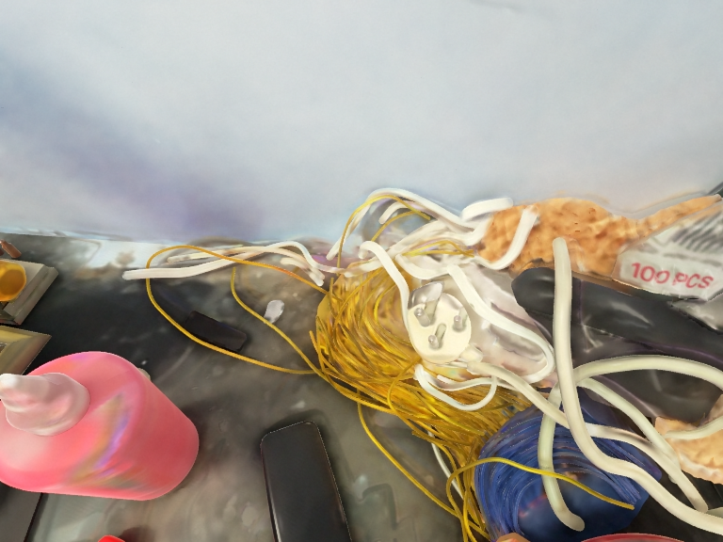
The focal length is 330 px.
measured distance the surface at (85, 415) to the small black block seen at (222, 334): 15.3 centimeters.
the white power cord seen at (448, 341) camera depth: 24.0 centimeters.
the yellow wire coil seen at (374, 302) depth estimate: 29.0 centimeters.
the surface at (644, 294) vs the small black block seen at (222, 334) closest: The surface at (644, 294).
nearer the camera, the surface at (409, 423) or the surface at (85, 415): The surface at (85, 415).
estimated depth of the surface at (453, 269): 27.5 centimeters.
